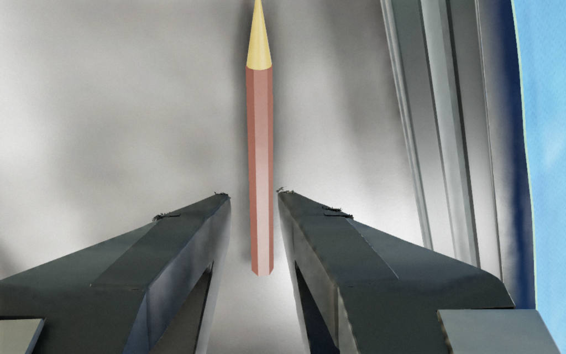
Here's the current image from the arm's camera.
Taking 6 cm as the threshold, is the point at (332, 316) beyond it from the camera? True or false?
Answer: true
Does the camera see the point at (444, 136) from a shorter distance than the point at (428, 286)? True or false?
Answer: false
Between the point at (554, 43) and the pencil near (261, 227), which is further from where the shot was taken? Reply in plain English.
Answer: The pencil near (261, 227) sits farther back.
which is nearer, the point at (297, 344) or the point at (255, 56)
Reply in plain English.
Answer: The point at (255, 56) sits closer.
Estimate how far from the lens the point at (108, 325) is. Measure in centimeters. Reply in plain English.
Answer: Somewhere near 8.5 cm.
